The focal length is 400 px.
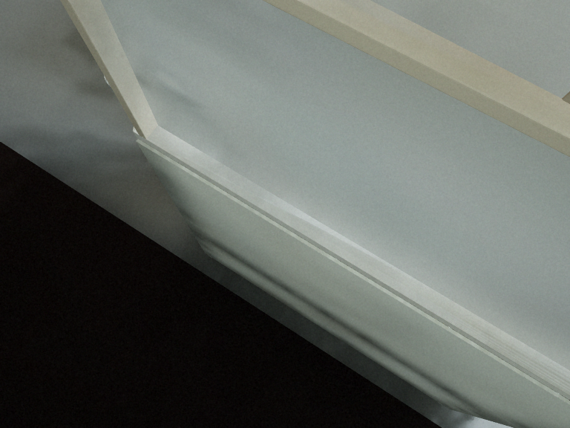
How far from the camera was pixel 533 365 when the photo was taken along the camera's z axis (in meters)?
0.36

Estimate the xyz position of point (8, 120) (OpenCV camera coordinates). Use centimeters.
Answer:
(-71.8, -24.4, 105.0)

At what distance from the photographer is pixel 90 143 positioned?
103.6cm

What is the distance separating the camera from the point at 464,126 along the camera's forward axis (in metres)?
0.19

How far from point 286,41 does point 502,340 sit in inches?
12.91

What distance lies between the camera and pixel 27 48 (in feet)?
3.70

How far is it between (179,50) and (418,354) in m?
0.48

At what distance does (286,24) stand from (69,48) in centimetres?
117.0

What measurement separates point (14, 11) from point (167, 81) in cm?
118.2

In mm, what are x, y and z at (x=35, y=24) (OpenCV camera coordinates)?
(-714, -542, 1156)

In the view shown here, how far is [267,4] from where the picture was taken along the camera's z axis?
19.5cm

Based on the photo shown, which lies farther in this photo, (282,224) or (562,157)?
(282,224)

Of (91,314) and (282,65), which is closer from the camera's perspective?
(282,65)

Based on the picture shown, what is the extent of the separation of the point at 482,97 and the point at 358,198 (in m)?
0.17

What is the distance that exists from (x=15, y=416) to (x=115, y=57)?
83.7cm

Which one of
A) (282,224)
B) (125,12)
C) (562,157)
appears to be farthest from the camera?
(282,224)

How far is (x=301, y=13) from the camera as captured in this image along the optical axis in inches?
6.18

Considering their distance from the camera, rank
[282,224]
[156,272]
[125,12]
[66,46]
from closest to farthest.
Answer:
[125,12], [282,224], [156,272], [66,46]

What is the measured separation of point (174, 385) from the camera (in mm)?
849

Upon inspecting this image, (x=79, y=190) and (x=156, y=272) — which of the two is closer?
(x=156, y=272)

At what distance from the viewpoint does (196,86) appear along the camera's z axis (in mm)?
309

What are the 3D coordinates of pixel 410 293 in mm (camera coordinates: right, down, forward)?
(119, 75, 382)

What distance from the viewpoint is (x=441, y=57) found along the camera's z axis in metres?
0.15
